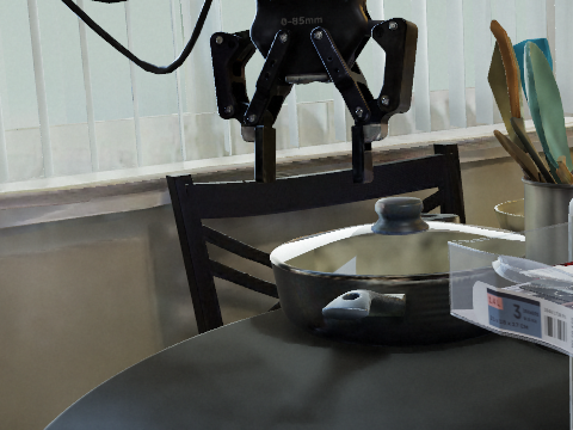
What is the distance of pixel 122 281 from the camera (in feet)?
4.246

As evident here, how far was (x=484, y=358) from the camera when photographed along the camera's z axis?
85.6 cm

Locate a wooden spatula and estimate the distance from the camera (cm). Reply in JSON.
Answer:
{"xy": [519, 160], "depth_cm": 82.8}

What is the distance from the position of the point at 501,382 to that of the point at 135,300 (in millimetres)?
645

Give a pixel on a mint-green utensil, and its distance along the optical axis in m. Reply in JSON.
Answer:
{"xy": [537, 74], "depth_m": 0.803}

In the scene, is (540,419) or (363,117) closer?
(363,117)

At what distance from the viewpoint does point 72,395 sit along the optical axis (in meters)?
1.272

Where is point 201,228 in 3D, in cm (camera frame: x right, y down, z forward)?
(-11.0, 1.8, 122.5)

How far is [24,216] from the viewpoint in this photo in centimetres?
116.6

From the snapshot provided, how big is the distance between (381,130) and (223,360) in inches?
14.33

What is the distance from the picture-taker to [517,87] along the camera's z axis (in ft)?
2.943

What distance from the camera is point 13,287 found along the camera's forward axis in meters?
1.213

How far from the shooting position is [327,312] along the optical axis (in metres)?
0.687

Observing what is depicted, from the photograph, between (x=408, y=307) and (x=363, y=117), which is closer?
(x=363, y=117)

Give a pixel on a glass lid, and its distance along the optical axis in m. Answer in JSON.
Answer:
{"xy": [326, 255], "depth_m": 0.934}

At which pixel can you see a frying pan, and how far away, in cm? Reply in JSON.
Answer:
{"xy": [376, 311], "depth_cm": 83.7}

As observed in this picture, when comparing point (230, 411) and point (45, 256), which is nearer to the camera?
point (230, 411)

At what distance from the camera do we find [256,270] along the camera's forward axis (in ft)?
4.623

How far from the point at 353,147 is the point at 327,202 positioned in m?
0.777

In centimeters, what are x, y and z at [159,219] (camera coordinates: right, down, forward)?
(-17.7, 0.6, 131.5)

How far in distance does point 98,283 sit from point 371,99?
0.736 m
